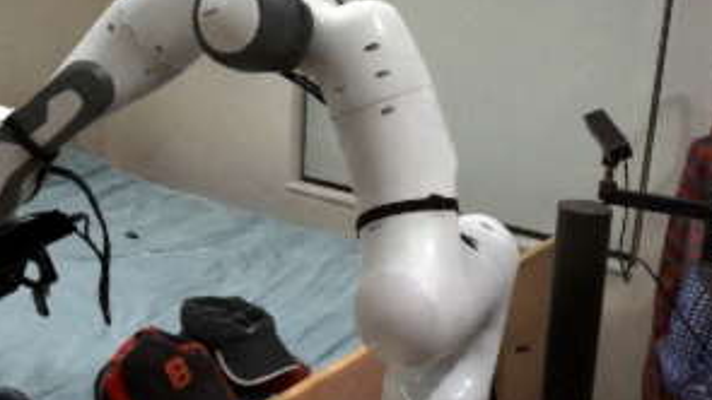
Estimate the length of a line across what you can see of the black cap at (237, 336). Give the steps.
Physical size ≈ 11.9 cm
Edge pixels: (218, 361), (261, 308)
Size in the image = √((261 - 218)² + (361 - 308)²) = 68 px
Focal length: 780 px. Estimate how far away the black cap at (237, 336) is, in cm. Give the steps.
Distance = focal length · physical size / size in the image = 780 · 11.9 / 68 = 136.5 cm
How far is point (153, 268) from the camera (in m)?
1.87
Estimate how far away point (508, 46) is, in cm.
236.9
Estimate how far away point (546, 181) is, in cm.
235.5
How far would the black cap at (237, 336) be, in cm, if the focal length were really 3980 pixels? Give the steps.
Distance = focal length · physical size / size in the image = 3980 · 11.9 / 68 = 696.5 cm
